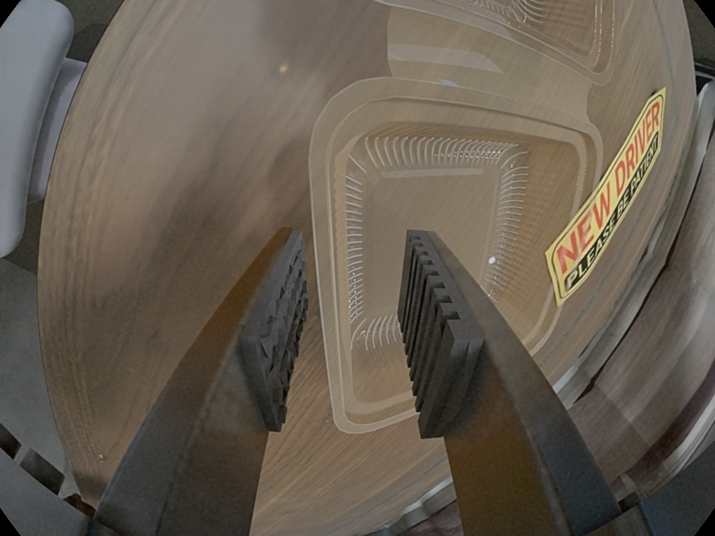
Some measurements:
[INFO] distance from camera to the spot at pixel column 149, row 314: 10 centimetres
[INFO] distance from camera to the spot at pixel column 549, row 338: 29 centimetres
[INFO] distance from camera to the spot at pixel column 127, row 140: 7 centimetres
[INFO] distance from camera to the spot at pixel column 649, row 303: 31 centimetres
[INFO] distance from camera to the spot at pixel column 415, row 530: 50 centimetres
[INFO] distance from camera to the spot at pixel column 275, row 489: 24 centimetres
